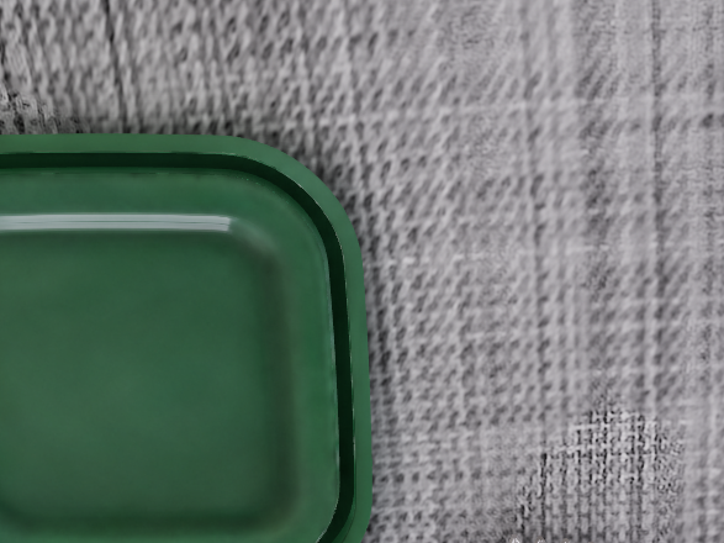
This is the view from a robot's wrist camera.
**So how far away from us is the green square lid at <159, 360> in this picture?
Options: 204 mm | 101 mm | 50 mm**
204 mm

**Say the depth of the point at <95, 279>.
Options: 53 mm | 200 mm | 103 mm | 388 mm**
200 mm

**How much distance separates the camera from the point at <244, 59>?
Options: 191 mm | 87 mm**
191 mm

